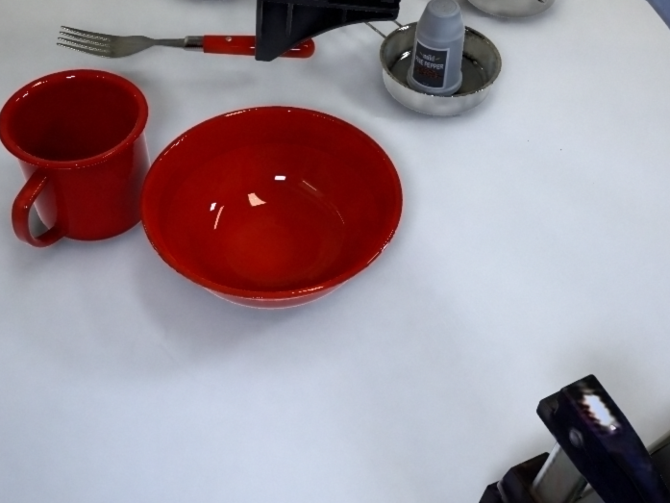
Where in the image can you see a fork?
(237,46)

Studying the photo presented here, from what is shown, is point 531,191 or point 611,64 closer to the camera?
point 531,191

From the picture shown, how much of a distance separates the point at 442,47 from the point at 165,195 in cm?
24.4

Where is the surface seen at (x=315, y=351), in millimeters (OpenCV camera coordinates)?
(-12, 62, 527)

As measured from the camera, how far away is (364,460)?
482mm

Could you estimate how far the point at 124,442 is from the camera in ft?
1.59

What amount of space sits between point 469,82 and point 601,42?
0.14m

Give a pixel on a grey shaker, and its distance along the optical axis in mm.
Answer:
(431, 62), 653 mm

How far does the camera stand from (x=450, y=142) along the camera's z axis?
0.65 meters

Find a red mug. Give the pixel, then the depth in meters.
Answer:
[44,124], 0.575 meters

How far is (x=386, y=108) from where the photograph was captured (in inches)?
26.43

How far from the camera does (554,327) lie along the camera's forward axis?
542mm

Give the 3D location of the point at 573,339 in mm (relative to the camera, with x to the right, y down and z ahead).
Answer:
(152, 56, 536)

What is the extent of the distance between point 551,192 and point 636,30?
0.23 metres

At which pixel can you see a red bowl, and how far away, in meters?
(216,190), 0.587 meters

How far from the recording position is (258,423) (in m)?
0.49

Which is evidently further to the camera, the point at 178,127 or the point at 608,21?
the point at 608,21

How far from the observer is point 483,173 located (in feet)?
2.06

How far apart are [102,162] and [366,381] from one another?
0.689ft

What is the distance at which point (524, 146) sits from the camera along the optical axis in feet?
2.12

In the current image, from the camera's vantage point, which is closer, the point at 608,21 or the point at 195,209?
the point at 195,209
